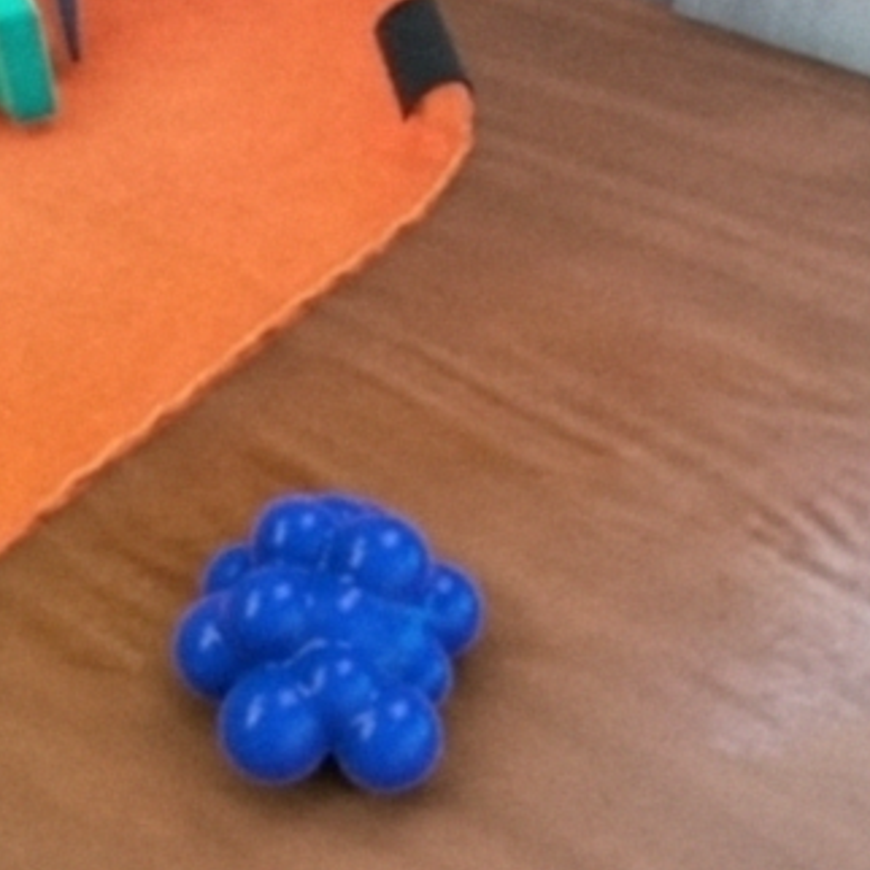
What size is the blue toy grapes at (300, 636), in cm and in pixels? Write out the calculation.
True size ≈ 4.2 cm
Endpoints: (197, 604), (448, 684)
Apparent size = sqrt((448 - 197)^2 + (684 - 604)^2) = 263 px
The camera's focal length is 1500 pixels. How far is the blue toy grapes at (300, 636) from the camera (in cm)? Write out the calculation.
Distance from the camera = focal length * true size / apparent size = 1500 * 4.2 / 263 = 24.0 cm
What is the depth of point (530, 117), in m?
0.379
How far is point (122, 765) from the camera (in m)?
0.239
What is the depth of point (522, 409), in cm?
29.8
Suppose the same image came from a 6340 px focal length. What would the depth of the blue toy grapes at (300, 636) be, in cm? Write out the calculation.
Distance from the camera = focal length * true size / apparent size = 6340 * 4.2 / 263 = 101.2 cm
